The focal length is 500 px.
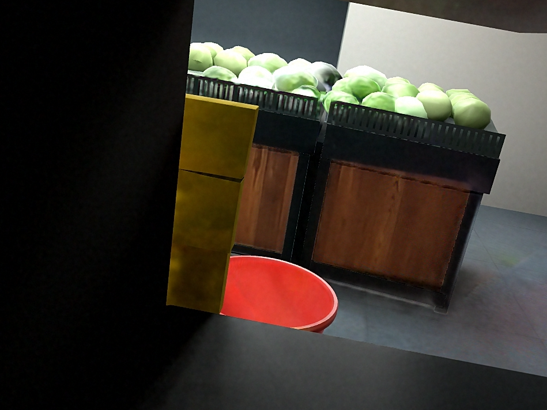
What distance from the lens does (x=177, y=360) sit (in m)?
0.491

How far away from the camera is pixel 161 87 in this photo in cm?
43.6

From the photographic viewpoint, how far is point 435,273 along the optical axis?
2286 millimetres

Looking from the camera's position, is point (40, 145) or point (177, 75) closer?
point (40, 145)

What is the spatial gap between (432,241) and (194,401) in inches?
77.40

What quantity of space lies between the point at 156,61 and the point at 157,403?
28.6 centimetres

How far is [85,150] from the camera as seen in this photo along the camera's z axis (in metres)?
0.317

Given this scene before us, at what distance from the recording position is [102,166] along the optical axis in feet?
1.140

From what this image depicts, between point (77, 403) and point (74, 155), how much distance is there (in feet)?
0.641

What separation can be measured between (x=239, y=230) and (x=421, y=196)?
86.9 centimetres

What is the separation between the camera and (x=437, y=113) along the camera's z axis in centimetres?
212.7

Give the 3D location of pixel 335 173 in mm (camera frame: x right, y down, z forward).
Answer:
(282, -145, 2268)

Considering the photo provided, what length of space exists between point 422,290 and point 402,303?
0.117 m

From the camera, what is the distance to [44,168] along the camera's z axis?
0.901 feet

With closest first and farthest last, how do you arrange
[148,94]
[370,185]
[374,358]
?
[148,94]
[374,358]
[370,185]

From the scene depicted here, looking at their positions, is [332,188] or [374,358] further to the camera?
[332,188]

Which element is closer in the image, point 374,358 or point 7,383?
point 7,383

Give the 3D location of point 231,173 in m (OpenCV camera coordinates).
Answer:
(-0.045, -0.035, 0.552)

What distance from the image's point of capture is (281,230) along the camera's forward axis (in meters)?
2.411

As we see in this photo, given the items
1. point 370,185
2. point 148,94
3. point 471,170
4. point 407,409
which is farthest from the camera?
point 370,185

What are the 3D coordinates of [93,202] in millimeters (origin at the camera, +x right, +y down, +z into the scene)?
(-120, -2, 344)

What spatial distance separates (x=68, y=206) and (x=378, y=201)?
2.036 meters

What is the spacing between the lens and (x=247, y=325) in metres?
0.561
